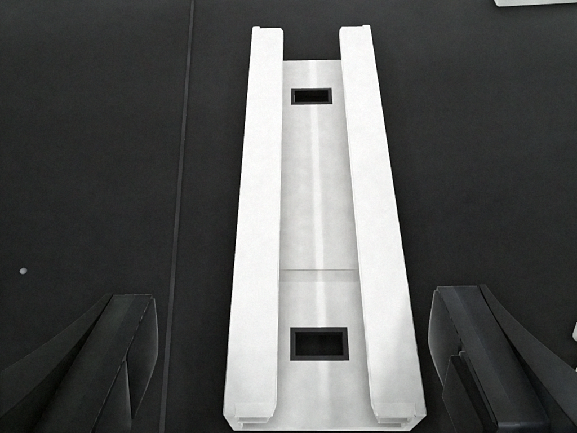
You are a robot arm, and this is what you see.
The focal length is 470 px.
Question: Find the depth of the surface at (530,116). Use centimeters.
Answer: I'd estimate 19.2 centimeters.

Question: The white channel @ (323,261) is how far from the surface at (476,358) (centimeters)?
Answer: I get 6.4 centimeters.

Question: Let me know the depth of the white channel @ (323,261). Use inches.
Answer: Around 6.0 inches.

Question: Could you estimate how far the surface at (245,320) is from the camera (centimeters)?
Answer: Its depth is about 12.5 centimeters.

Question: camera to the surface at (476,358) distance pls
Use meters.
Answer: Roughly 0.097 meters from the viewpoint.

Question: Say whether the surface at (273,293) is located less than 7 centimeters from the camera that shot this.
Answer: Nope

